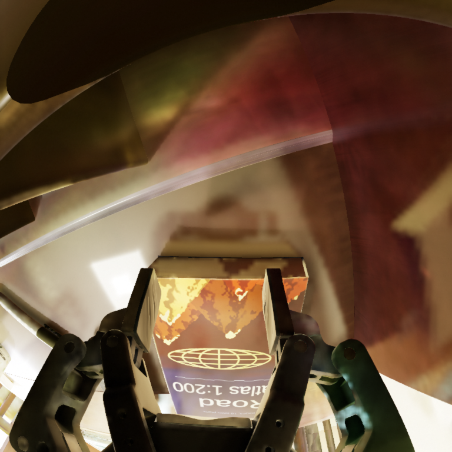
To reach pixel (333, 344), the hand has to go right.
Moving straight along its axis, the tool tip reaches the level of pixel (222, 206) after 5 centimeters.
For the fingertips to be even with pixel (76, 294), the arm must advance 3 centimeters.
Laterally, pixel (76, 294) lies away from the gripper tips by 13 centimeters to the left.
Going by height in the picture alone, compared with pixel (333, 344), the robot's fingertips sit higher.
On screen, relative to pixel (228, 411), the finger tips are higher.
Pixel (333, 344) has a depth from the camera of 19 centimeters.
